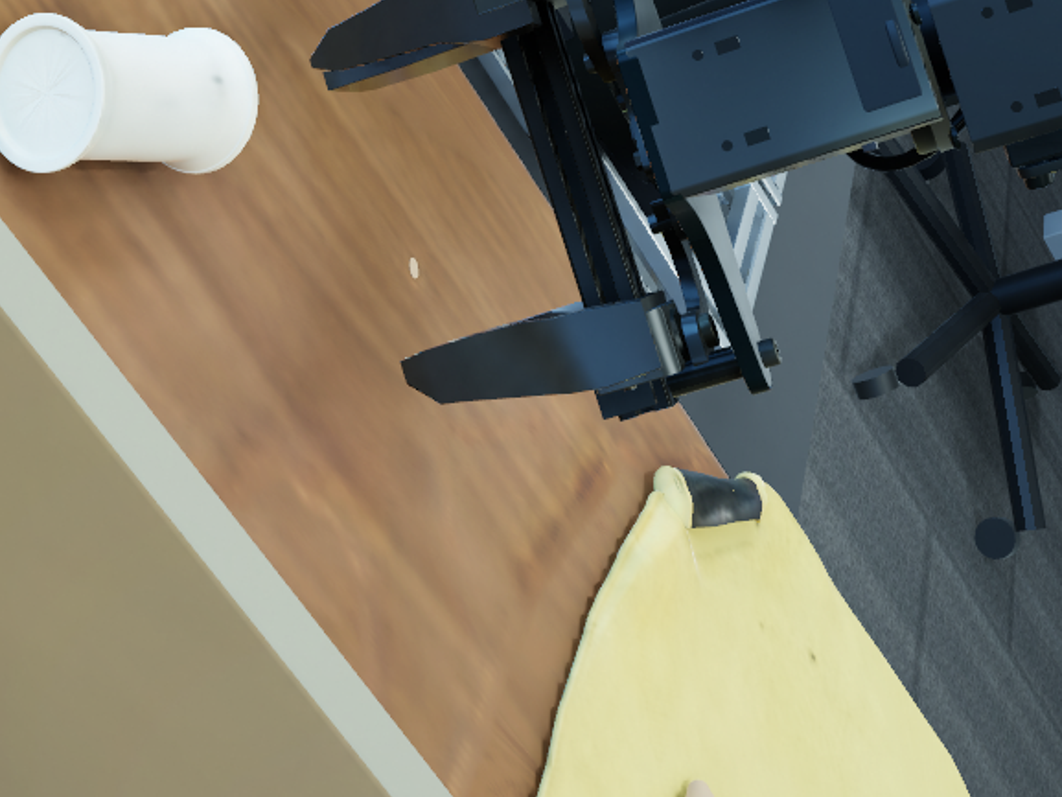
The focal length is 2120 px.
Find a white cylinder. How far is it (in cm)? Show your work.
Location: (196, 92)
Edge pixels: (118, 159), (120, 33)
Size in pixels = √((120 − 118)² + (159 − 33)²) = 126 px
True size ≈ 2.4 cm
Depth = focal length × true size ÷ size in pixels = 2120 × 2.4 ÷ 126 = 40.4 cm
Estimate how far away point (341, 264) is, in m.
0.491
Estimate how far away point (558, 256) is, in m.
0.582
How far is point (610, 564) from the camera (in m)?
0.548
